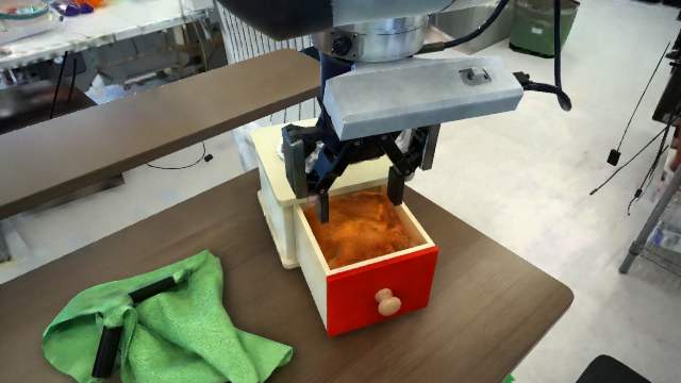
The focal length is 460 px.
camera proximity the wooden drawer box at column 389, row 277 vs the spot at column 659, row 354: the wooden drawer box at column 389, row 277
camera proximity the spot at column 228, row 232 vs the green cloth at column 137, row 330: the green cloth at column 137, row 330
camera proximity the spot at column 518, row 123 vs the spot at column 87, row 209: the spot at column 87, row 209
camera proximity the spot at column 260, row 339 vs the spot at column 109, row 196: the spot at column 260, row 339
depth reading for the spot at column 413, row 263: 44.4 cm
